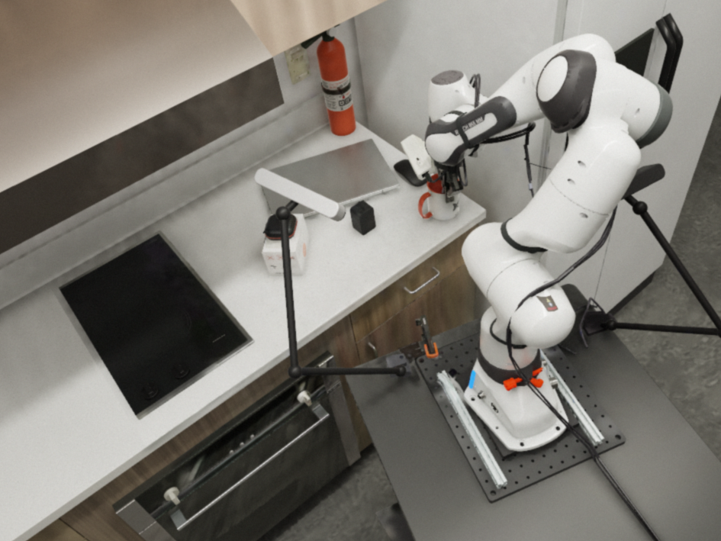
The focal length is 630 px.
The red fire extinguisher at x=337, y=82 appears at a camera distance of 1.80 m.
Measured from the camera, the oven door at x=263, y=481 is 1.72 m away.
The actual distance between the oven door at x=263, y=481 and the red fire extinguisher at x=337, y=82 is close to 1.13 m.
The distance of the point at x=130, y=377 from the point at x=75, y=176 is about 0.64 m.
